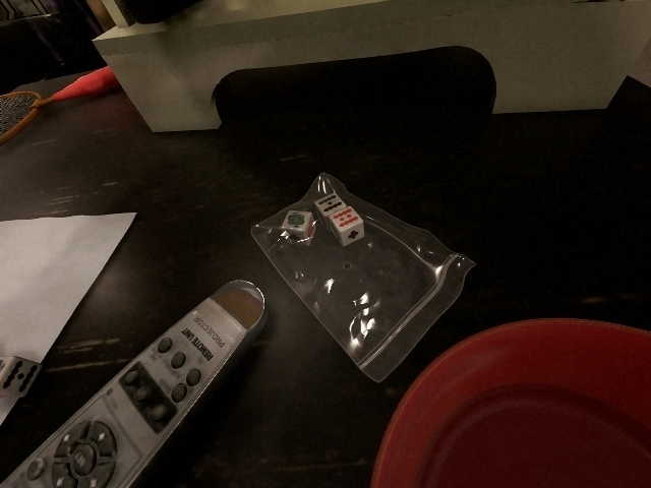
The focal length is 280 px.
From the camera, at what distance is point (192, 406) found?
0.115 m

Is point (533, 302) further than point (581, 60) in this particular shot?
No

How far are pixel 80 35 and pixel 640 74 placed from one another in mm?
1997

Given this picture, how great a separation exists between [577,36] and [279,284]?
10.02 inches

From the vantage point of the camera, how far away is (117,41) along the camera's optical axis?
0.236 meters

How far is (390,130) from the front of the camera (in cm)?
24.0

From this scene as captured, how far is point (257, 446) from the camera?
116 millimetres

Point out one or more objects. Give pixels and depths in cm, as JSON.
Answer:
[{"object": "badminton racket", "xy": [109, 81], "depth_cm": 39.4}, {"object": "clear plastic bag", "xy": [333, 250], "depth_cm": 14.8}, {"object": "silver remote", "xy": [193, 360], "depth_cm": 12.6}]

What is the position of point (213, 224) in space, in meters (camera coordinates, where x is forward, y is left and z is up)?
(0.203, 0.082, 0.015)

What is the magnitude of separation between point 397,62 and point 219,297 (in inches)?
12.89

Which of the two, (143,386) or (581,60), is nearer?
(143,386)

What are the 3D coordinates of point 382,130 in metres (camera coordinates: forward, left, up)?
(0.242, -0.050, 0.099)

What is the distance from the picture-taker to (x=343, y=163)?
22.3 centimetres

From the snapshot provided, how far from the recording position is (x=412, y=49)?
205 mm

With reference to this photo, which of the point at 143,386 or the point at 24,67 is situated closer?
the point at 143,386

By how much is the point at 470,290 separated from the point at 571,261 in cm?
5.5

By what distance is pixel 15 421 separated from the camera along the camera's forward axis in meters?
0.138

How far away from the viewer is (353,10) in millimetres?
193
